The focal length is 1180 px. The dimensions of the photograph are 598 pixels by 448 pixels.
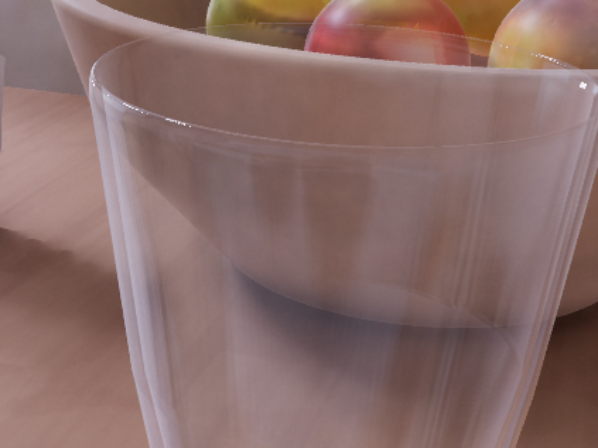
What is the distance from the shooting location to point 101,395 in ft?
1.183

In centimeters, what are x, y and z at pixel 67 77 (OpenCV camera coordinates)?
(-13.5, -8.5, 69.1)

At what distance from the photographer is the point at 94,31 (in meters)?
0.372

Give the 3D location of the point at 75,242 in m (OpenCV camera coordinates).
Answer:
(-0.090, 0.008, 0.476)

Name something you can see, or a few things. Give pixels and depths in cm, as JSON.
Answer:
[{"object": "clear drinking glass", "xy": [396, 366], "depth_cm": 13.9}]

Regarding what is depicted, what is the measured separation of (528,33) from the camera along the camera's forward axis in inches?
14.78

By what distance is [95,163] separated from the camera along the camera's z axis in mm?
573

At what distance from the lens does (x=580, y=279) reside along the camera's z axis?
1.267 feet

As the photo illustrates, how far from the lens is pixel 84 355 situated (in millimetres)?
385

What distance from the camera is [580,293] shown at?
0.402 metres

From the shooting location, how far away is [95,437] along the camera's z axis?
0.337 metres
